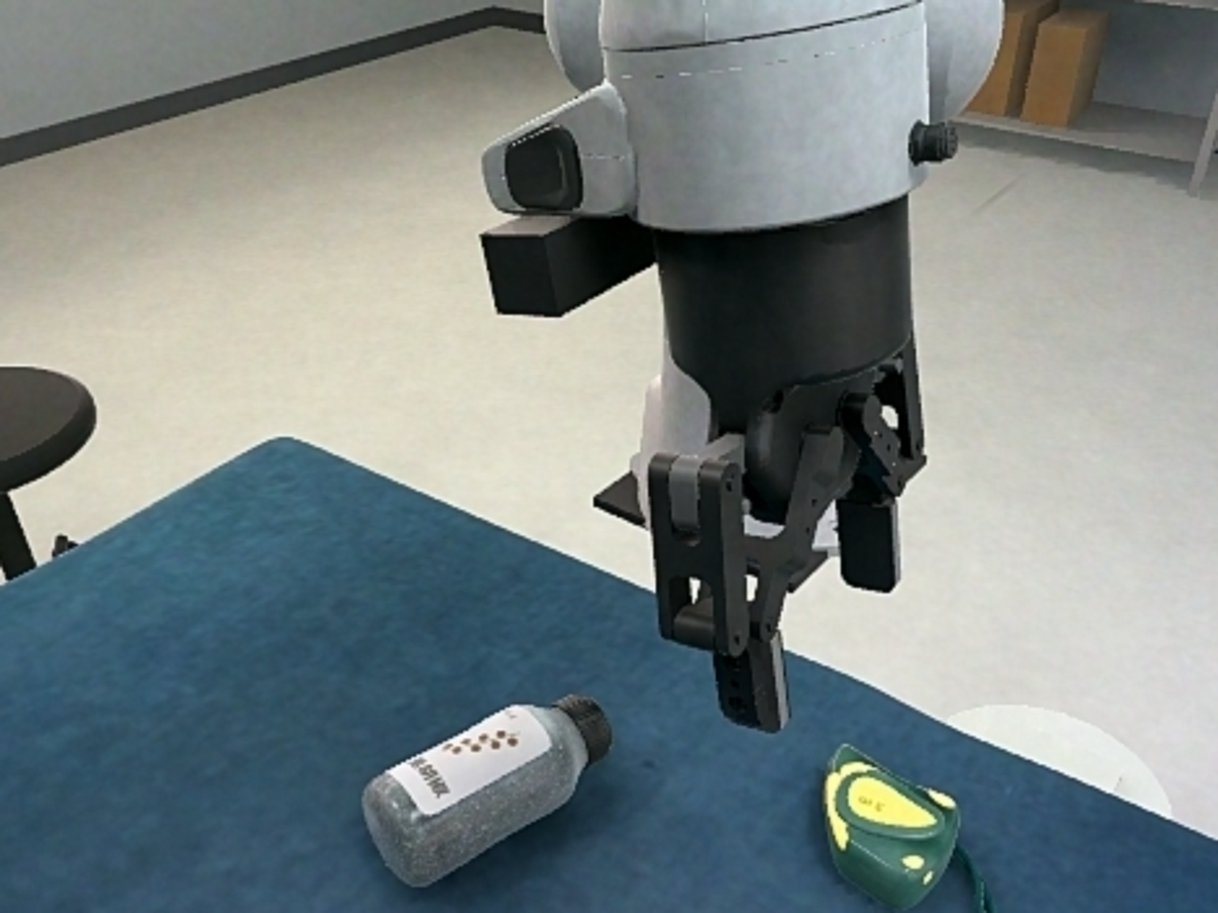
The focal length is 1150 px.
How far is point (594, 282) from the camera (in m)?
0.357
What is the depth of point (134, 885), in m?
0.575
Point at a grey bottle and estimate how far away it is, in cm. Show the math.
Location: (409, 802)
Opposite edges: (377, 845), (577, 731)
Apparent size = sqrt((577 - 377)^2 + (845 - 731)^2) = 230 px
Physical size: about 11.4 cm
Distance = focal length * physical size / apparent size = 1150 * 11.4 / 230 = 57.0 cm
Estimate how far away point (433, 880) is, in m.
0.558
